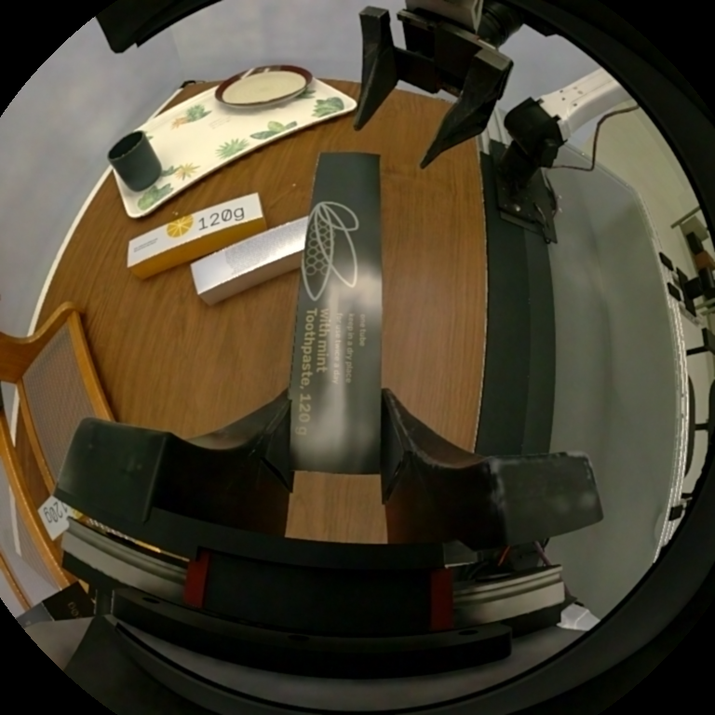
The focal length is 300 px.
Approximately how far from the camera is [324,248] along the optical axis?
0.135 metres

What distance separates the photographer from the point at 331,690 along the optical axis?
0.58 inches

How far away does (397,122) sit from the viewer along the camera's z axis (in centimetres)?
42.2

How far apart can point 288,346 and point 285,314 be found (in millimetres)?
38

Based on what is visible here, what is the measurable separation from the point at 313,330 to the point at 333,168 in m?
0.103

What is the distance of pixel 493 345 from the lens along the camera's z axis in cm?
33.6

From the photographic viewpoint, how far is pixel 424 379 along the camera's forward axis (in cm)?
32.4

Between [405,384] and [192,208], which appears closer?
[405,384]

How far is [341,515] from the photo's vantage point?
28.5cm

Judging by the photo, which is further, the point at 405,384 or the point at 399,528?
the point at 405,384

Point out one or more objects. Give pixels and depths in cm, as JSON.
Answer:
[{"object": "silver toothpaste box", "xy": [230, 268], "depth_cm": 29.3}, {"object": "dark cup", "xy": [131, 152], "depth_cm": 26.6}, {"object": "black toothpaste box", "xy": [346, 406], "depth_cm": 11.6}, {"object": "beige plate", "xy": [253, 88], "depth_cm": 41.5}]

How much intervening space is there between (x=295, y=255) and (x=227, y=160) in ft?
0.754

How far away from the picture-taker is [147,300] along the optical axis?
12.38 inches

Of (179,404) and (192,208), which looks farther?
(192,208)

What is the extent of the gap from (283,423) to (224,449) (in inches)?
1.88

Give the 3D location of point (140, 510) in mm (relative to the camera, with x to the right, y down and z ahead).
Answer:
(-27, 19, 26)

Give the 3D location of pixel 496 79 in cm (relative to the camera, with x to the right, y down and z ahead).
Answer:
(9.4, -18.7, 12.1)

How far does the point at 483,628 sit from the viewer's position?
0.023 metres
